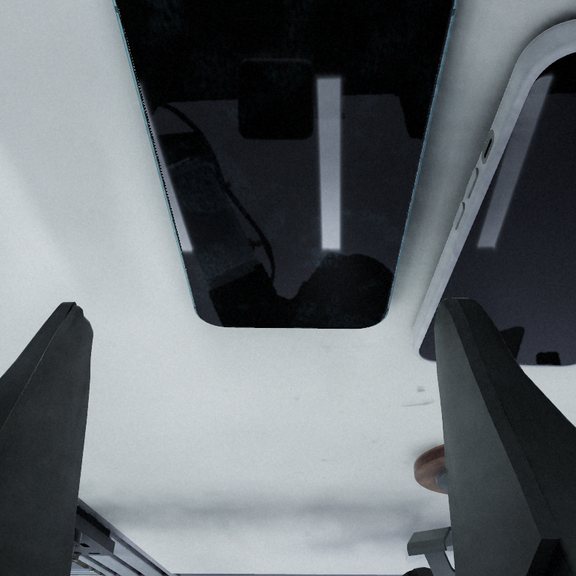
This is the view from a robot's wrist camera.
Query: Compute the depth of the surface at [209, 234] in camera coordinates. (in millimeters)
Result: approximately 190 millimetres
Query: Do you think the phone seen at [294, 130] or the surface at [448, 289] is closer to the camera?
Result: the phone seen at [294, 130]
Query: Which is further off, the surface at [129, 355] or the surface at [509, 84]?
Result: the surface at [129, 355]
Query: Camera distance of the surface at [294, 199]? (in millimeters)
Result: approximately 175 millimetres
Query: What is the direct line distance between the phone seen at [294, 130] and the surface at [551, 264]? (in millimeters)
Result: approximately 97 millimetres
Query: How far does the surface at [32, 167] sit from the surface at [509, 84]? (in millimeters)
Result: approximately 132 millimetres
